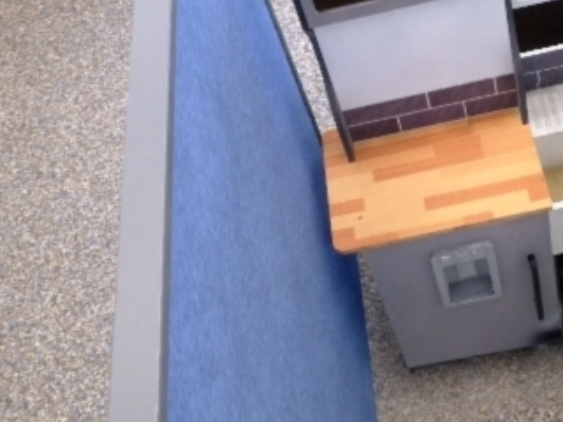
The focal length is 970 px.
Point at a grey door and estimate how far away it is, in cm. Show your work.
Position in the image: (440, 296)
Edge pixels: (387, 311), (555, 275)
Size in pixels = sqrt((555 - 387)^2 + (311 - 275)^2) = 172 px
True size: about 33.5 cm
Depth = focal length * true size / size in pixels = 970 * 33.5 / 172 = 188.9 cm
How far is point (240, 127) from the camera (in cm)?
133.0
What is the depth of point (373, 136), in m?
1.860
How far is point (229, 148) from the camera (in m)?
1.241
